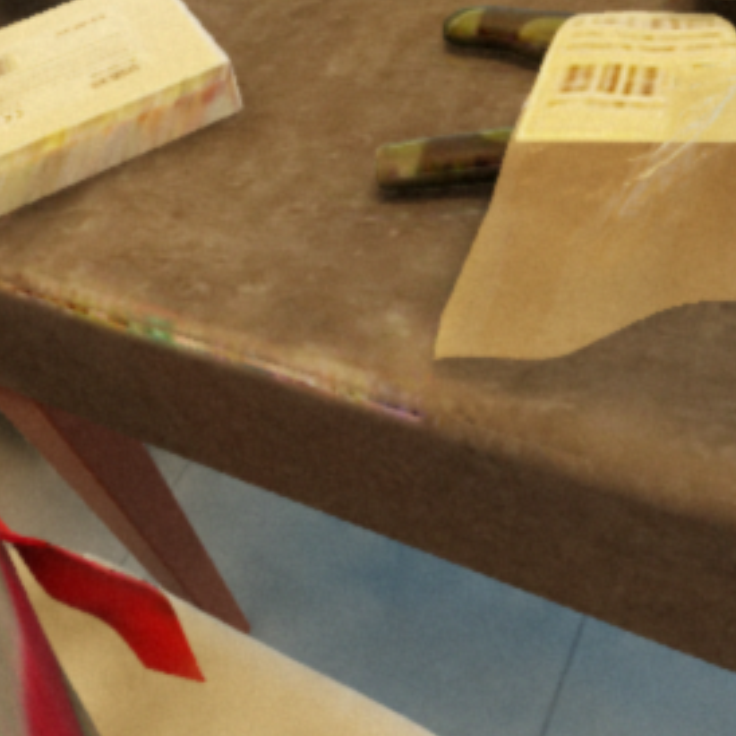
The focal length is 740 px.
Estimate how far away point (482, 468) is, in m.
0.173
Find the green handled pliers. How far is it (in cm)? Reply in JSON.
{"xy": [439, 159], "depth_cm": 19.6}
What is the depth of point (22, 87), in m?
0.247
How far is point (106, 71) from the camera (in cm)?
24.3
